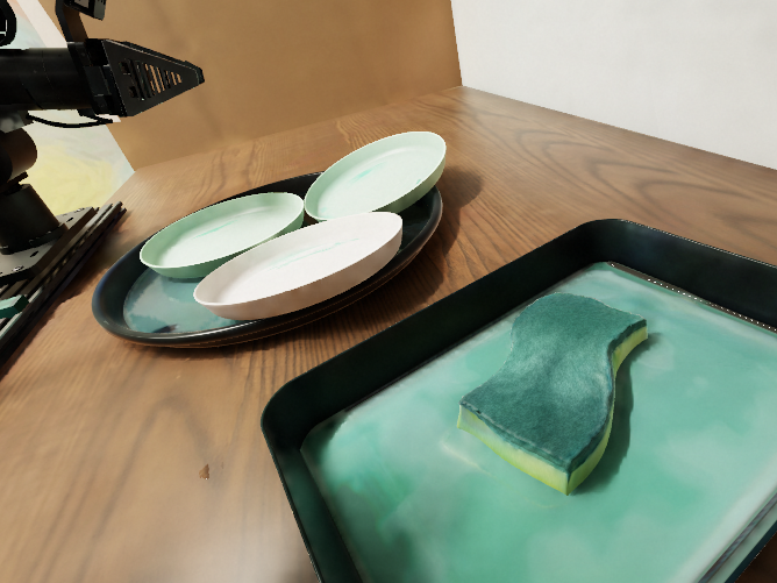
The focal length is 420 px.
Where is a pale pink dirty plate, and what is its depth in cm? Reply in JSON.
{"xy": [248, 276], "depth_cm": 41.6}
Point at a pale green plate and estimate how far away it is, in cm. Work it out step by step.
Position in the image: (185, 249)
Edges: (151, 268), (296, 195)
Size in pixels = sqrt((296 - 151)^2 + (268 - 195)^2) = 162 px
True size: about 18.7 cm
Distance = focal length * true size / size in pixels = 420 * 18.7 / 162 = 48.5 cm
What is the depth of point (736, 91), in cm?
43.3
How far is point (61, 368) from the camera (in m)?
0.357
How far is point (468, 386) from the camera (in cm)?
24.5
